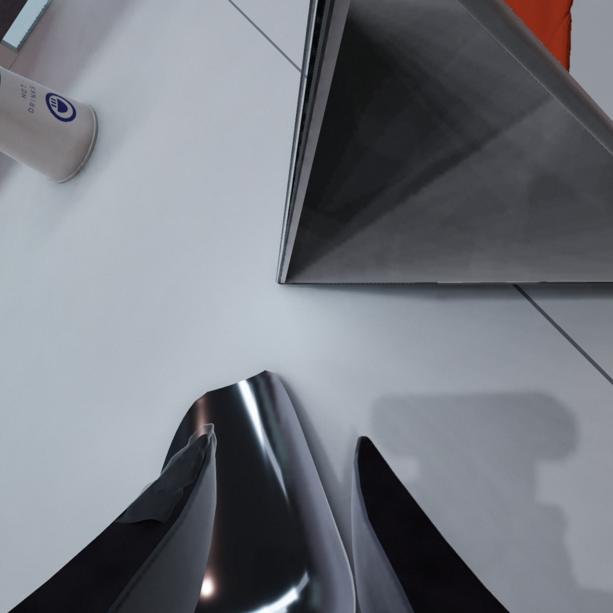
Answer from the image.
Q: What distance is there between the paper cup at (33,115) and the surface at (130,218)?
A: 11.1cm.
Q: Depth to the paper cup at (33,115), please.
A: 38.4cm.
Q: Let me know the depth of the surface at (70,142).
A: 40.9cm.
